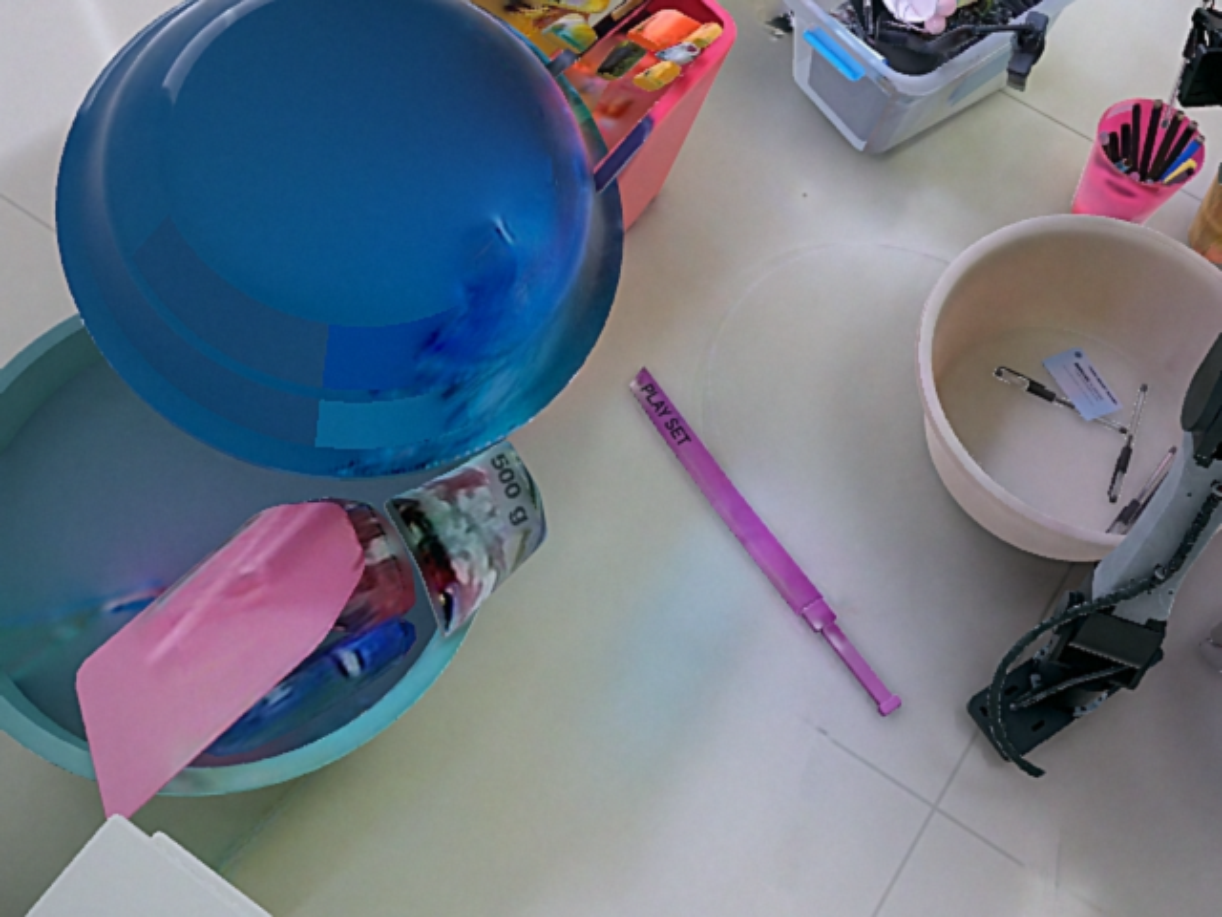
the printed bag located at column 470, row 535_width:
0.4 feet
distance from the beige basin located at column 990, row 318 to the pink bag located at column 197, row 661:
2.9 feet
the pink bag located at column 197, row 661 maximum length:
0.9 feet
the blue plastic tub located at column 398, row 325 distance from viewpoint:
3.8 feet
